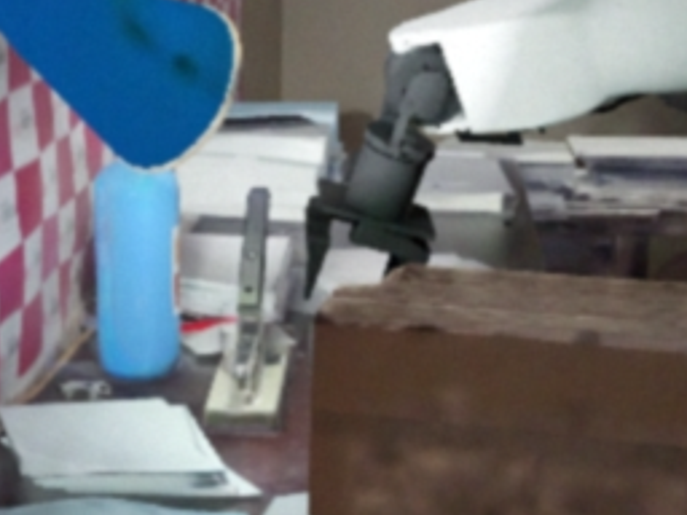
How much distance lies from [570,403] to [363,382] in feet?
0.275

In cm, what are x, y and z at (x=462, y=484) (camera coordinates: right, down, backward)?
(4.9, 9.4, -59.2)

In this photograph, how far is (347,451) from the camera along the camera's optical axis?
60.1 cm

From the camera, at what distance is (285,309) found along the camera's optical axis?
153.6cm

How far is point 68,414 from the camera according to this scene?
1144 millimetres

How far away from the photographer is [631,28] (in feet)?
3.512

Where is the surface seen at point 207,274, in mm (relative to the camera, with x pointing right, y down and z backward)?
(-145, 18, -1516)

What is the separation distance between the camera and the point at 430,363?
58.8 cm

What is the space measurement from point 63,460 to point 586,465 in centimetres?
53.8

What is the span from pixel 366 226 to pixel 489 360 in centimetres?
65.0

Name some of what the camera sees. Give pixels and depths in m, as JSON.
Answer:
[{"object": "blue plastic bottle", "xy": [132, 331], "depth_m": 1.285}, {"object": "blue desk lamp", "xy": [167, 54], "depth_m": 0.876}, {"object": "clay brick", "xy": [642, 443], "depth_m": 0.576}]

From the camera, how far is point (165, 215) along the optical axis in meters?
1.277

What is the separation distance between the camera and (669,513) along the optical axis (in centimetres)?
57.6

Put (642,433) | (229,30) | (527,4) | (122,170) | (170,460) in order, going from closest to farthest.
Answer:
(642,433) → (229,30) → (170,460) → (527,4) → (122,170)

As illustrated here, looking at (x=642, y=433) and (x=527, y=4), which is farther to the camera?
(x=527, y=4)

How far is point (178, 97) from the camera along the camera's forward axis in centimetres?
88.5

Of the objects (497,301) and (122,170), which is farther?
(122,170)

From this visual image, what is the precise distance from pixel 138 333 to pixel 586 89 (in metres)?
0.453
